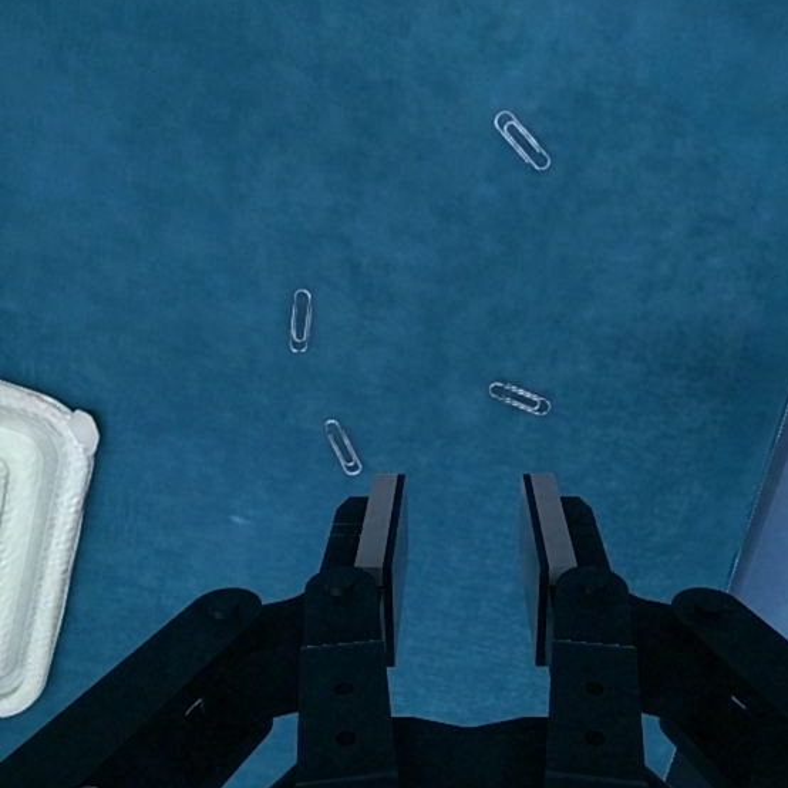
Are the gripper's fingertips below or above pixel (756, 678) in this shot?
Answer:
Above.
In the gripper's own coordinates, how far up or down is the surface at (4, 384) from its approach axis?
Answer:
Down: 2.0 inches.
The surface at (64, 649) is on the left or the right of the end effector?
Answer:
Left.
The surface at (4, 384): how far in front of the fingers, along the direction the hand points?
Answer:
7.6 inches.
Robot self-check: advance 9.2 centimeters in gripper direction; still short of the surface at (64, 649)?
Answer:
Yep.
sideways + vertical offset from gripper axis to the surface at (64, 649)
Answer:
Left: 7.6 inches, down: 7.5 inches.
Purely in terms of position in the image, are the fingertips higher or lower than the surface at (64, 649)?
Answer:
Higher.
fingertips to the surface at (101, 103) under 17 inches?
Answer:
Yep.
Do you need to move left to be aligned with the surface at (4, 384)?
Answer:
Yep.
